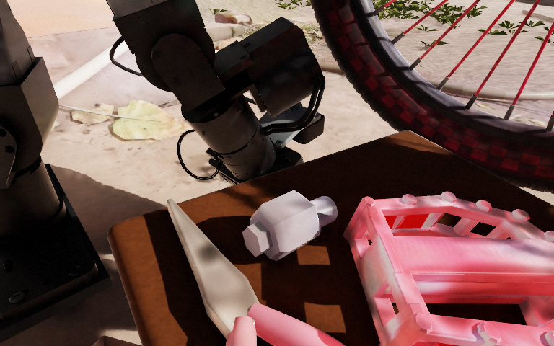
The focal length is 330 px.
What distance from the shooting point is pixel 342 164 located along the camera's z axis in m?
0.215

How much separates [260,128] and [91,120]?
0.504 meters

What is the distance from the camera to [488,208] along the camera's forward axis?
0.143m

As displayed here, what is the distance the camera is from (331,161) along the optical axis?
217 mm

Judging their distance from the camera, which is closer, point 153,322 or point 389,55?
point 153,322

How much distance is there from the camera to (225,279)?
126 mm

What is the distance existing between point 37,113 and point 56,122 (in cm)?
48.2

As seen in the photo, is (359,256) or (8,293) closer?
(359,256)

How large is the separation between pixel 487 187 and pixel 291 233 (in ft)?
0.473

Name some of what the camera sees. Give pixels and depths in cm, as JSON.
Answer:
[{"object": "pliers", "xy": [242, 324], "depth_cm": 11.0}, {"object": "white hose", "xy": [59, 86], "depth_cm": 67.0}, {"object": "large yellow leaf", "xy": [150, 126], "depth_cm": 69.6}]

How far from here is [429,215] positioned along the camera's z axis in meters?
0.159

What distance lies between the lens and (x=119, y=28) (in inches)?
8.62

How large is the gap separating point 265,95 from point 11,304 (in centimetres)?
25.1

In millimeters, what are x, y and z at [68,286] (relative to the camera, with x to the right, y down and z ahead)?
(-165, 90, 260)

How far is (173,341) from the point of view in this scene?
0.376 feet

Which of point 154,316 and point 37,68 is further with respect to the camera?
point 37,68

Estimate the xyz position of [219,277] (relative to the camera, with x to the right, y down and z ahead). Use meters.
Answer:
(-0.022, 0.040, 0.126)

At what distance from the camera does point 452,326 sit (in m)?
0.099
